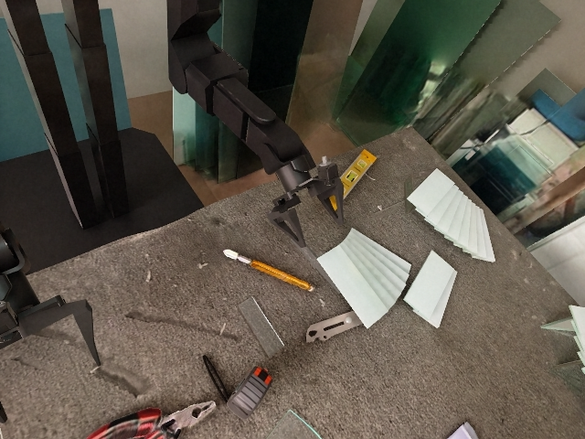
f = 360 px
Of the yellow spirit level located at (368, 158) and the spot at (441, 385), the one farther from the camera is the yellow spirit level located at (368, 158).
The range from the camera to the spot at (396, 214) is 33.8 inches.
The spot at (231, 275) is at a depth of 25.8 inches.
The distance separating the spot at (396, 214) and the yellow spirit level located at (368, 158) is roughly 6.2 inches.
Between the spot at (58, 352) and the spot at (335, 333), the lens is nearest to the spot at (58, 352).
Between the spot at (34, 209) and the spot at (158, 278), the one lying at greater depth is the spot at (34, 209).
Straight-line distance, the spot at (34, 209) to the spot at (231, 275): 32.5 inches.
